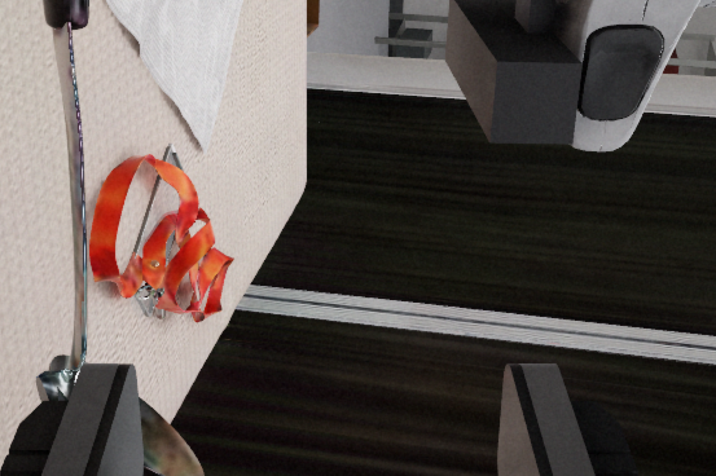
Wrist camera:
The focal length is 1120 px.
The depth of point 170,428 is 43.5 centimeters.
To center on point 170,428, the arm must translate left.
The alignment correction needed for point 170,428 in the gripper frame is 6.1 centimeters to the left and 17.6 centimeters down.
